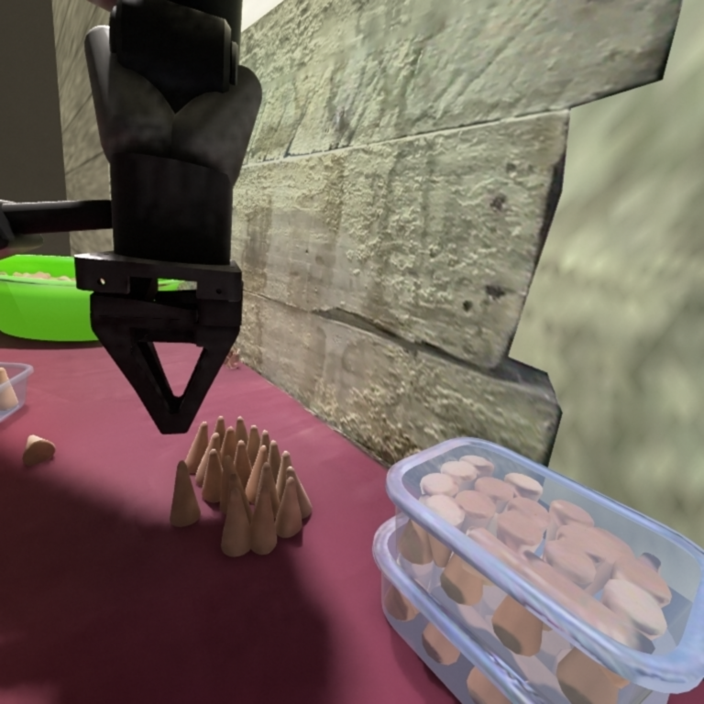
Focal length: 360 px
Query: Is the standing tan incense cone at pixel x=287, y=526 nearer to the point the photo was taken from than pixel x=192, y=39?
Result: No.
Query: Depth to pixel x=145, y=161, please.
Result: 16.0cm.
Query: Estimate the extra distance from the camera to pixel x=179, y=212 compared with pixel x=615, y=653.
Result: 6.6cm.
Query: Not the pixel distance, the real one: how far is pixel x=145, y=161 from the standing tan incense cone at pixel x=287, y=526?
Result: 21.2cm.
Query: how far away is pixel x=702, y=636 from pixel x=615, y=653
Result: 3.3cm.
